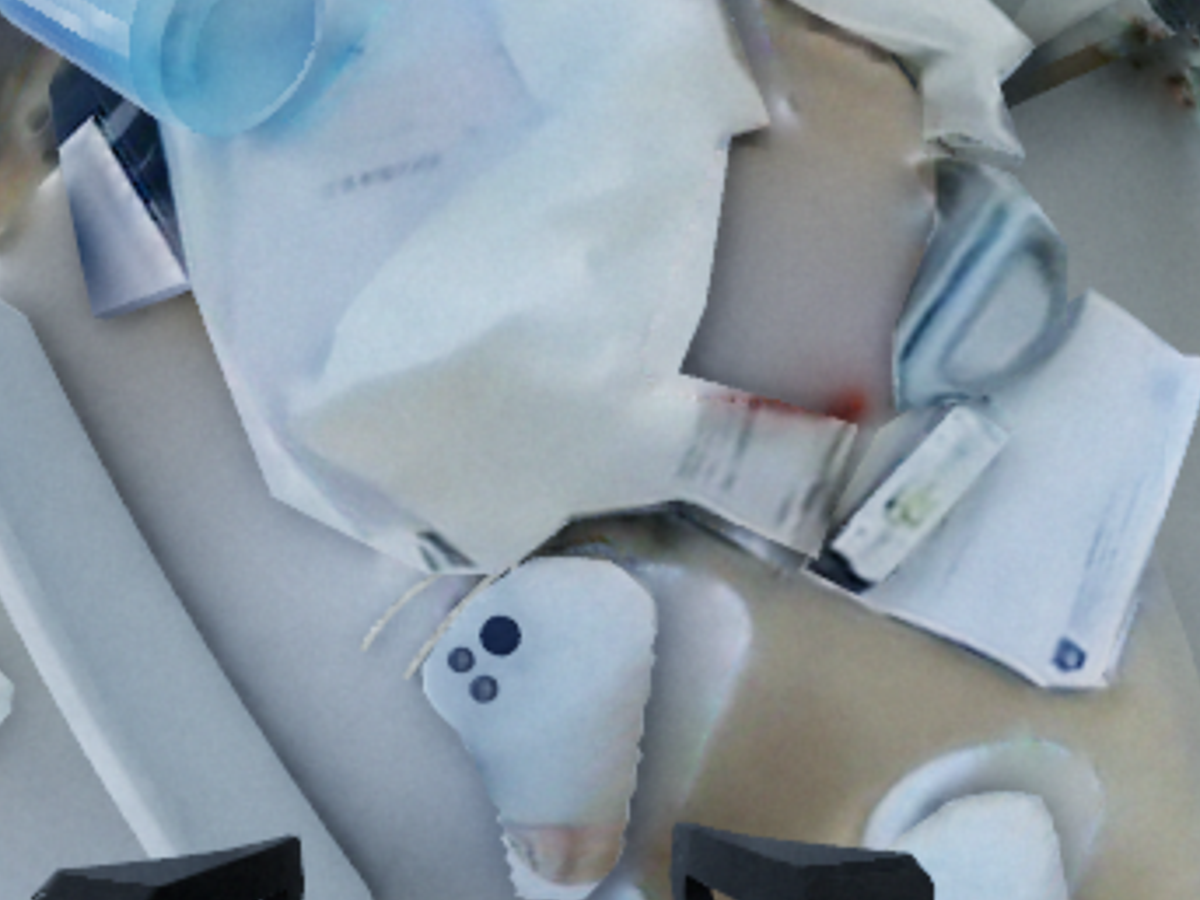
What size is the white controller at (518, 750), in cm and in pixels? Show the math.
Real span: about 10.4 cm
Edge pixels: (507, 857), (540, 557)
Apparent span = sqrt((540 - 507)^2 + (857 - 557)^2) = 302 px
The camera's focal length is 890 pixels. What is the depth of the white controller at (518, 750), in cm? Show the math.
Depth = focal length * real span / apparent span = 890 * 10.4 / 302 = 30.6 cm
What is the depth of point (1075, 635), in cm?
27.2
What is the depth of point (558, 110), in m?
0.288
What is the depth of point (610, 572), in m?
0.293
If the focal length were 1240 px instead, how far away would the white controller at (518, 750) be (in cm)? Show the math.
Depth = focal length * real span / apparent span = 1240 * 10.4 / 302 = 42.7 cm
